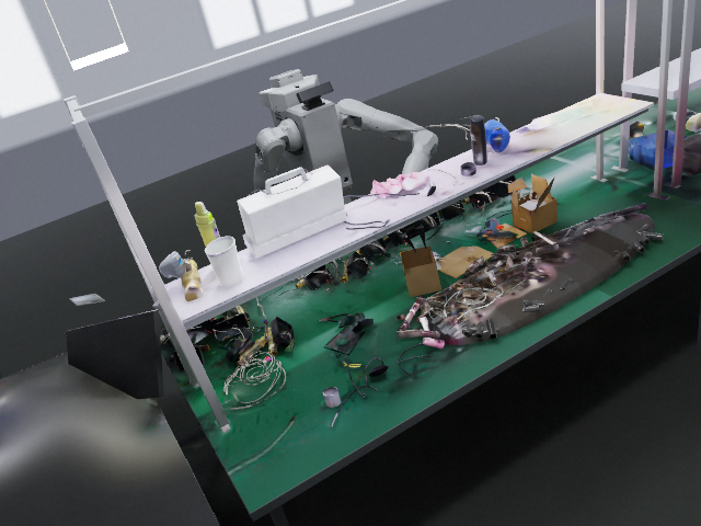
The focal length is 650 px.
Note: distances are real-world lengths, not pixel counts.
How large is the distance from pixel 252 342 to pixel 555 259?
1.330 m

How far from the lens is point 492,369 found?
2.369 m

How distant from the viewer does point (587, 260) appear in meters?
2.728

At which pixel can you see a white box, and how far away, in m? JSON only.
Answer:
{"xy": [271, 219], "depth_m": 2.372}

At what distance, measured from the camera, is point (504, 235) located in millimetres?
3089

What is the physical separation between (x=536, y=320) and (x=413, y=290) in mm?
550

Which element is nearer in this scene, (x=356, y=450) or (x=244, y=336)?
(x=356, y=450)

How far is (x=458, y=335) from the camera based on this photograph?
2.524 meters

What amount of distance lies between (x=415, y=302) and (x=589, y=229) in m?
0.852

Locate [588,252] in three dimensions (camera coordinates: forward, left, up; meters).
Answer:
(2.769, -1.009, 0.044)

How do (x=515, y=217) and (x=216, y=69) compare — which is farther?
(x=515, y=217)

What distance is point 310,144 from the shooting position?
305.3 cm

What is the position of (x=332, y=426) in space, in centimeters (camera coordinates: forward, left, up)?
(227.5, 6.3, -57.0)

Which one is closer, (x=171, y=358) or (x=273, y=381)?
(x=273, y=381)

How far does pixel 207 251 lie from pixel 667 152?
2.426 m

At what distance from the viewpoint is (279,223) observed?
2400mm

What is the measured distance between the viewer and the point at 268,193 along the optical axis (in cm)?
236.1

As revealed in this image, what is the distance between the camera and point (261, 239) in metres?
2.399
